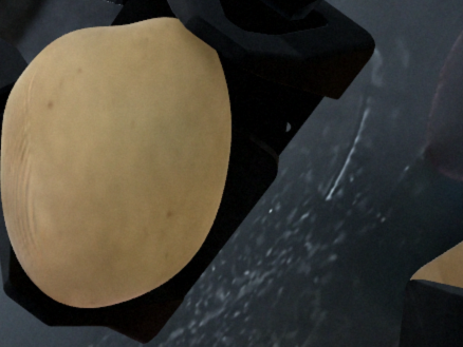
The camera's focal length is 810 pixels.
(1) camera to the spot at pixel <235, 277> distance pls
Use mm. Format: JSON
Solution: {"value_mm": 513}
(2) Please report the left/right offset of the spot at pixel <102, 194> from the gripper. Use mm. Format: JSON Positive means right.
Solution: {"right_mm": -10}
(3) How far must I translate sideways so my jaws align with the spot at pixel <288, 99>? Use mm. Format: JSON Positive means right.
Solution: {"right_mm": 45}
